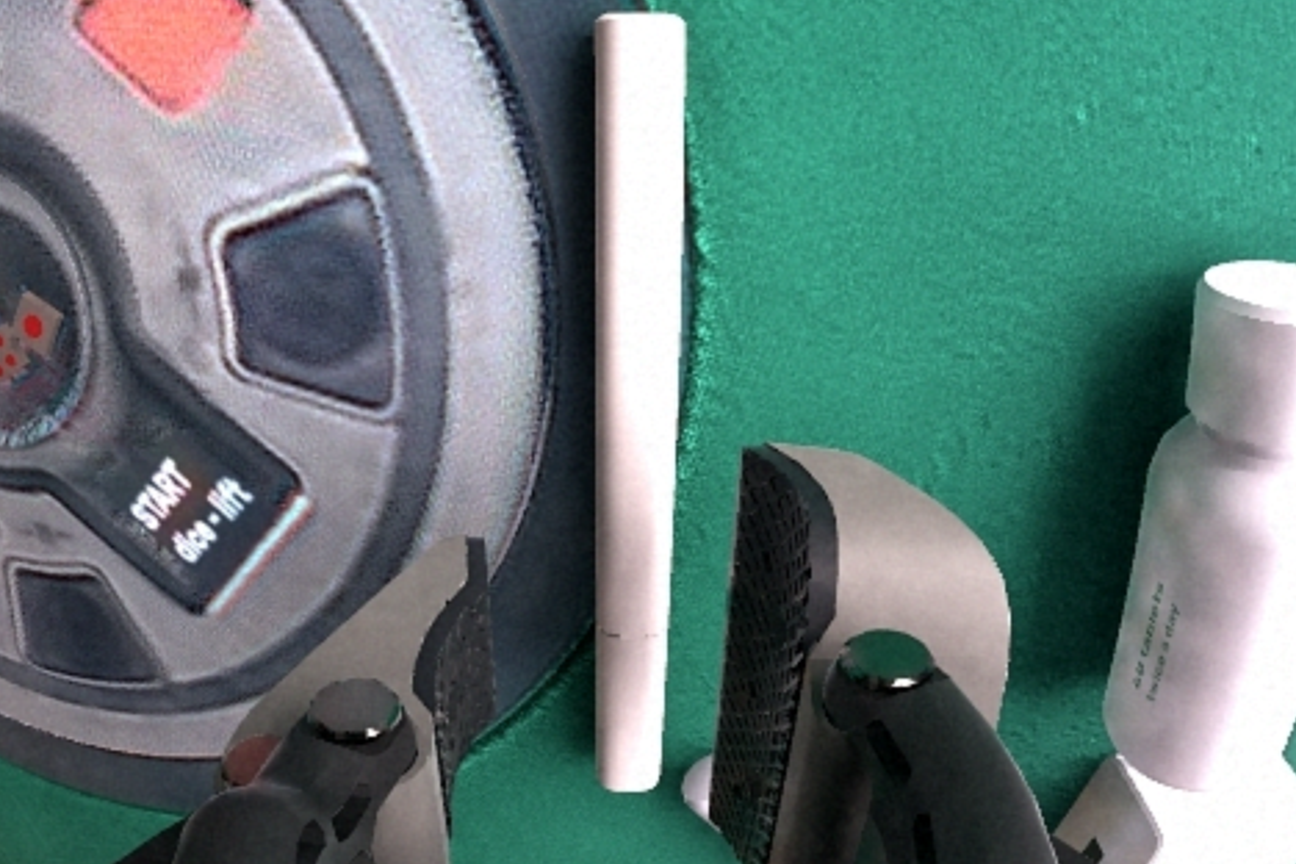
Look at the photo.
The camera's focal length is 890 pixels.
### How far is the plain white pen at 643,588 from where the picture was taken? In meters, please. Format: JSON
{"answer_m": 0.132}

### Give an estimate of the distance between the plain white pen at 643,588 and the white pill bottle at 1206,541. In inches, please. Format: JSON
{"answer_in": 3.5}

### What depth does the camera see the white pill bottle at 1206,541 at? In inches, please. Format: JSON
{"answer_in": 4.3}

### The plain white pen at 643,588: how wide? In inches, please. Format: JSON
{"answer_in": 0.5}

